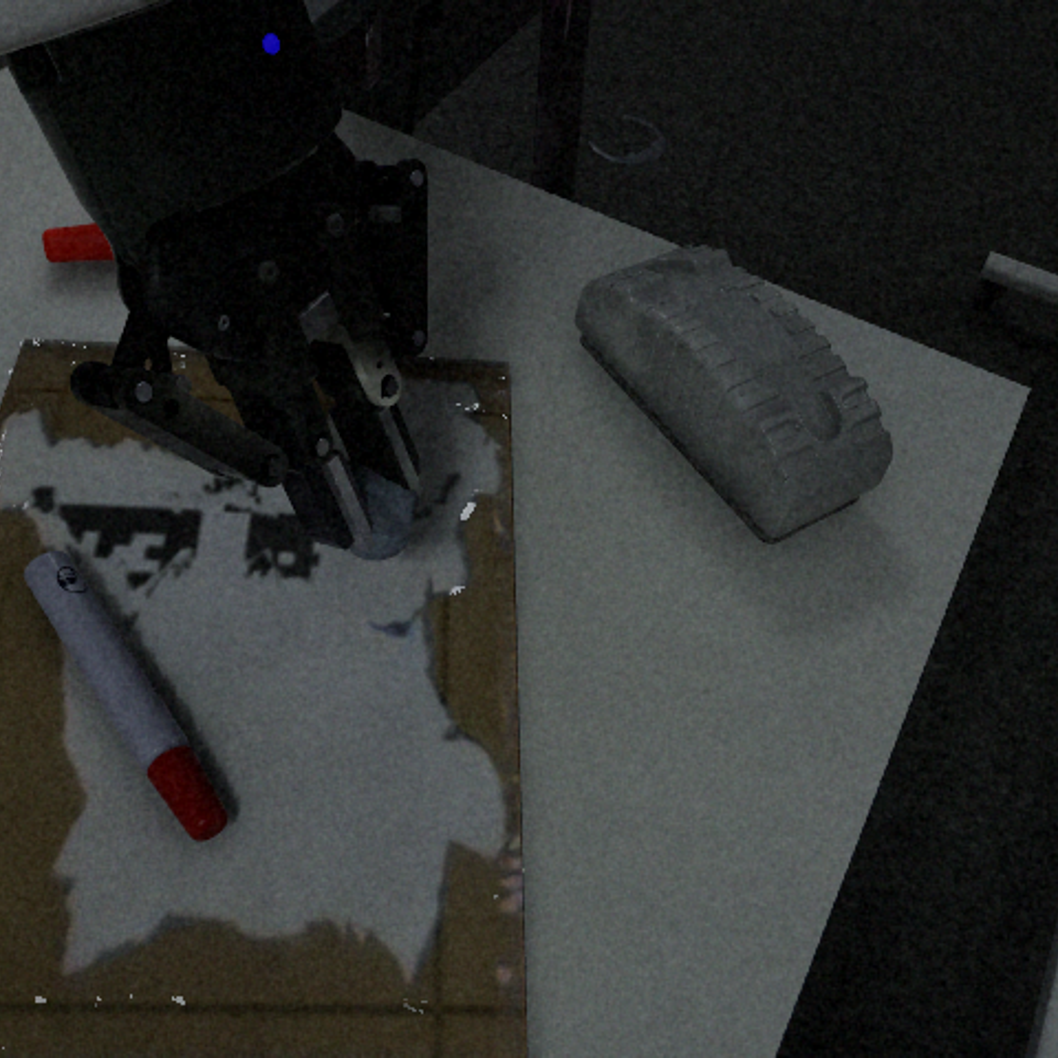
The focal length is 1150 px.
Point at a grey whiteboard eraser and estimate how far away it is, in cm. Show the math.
Position in the image: (671, 353)
Edges: (633, 264), (852, 504)
Apparent size = √((852 - 633)² + (504 - 264)²) = 325 px
Actual size ≈ 13.4 cm
Distance = focal length · actual size / apparent size = 1150 · 13.4 / 325 = 47.4 cm
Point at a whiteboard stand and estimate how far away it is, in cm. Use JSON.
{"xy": [1056, 1030], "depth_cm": 86.5}
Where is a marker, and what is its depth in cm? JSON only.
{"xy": [65, 594], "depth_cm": 39.8}
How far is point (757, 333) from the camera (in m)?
0.46
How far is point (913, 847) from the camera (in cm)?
117.5
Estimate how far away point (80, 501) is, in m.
0.44
